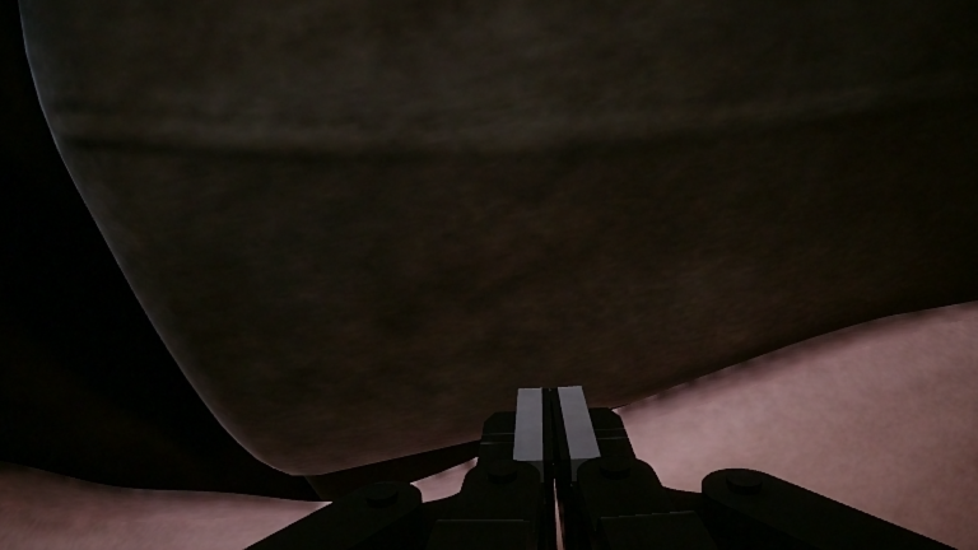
### To center the surface at (353,196) on the gripper's axis, what sideways and vertical motion is required (centimetres)?
Move the gripper 4.2 centimetres left and 5.1 centimetres up.

### How far must the arm move sideways so the gripper is aligned with the surface at (47,364) (centimetres)?
Best guess: 14.1 centimetres left.

### How should I move, left or right, to get my gripper in line with the surface at (163,429)?
The surface at (163,429)? left.

### Suppose you drive the end effector forward by 10 centimetres. Would you still come up short of the surface at (47,364)? Answer yes or no.
no

